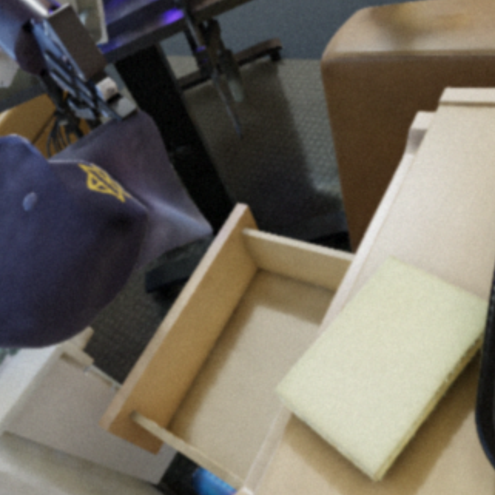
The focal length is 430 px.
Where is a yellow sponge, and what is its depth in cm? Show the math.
Position in the image: (343, 390)
Opposite edges: (324, 439), (448, 283)
Apparent size = √((448 − 324)² + (439 − 283)²) = 199 px
Physical size ≈ 11.4 cm
Distance from the camera = focal length × physical size ÷ apparent size = 430 × 11.4 ÷ 199 = 24.6 cm
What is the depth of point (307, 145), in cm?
143.7
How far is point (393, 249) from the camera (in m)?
0.300
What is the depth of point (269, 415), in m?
0.606
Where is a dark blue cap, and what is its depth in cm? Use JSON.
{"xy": [37, 286], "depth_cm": 30.4}
